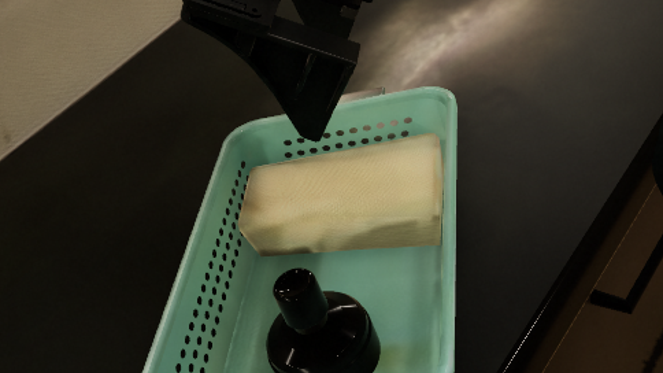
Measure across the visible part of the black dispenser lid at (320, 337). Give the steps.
Actual span ≈ 6.7 cm
Endpoints: (268, 330), (380, 345)
Span in pixels = √((380 − 268)² + (345 − 330)²) = 113 px
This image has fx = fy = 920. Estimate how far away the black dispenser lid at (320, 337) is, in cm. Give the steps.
Depth = focal length × actual span / span in pixels = 920 × 6.7 / 113 = 54.5 cm
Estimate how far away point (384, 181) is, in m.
0.623
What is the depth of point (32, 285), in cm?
72.0
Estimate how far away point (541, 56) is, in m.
0.754
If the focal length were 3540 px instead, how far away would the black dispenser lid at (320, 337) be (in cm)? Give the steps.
Depth = focal length × actual span / span in pixels = 3540 × 6.7 / 113 = 209.9 cm
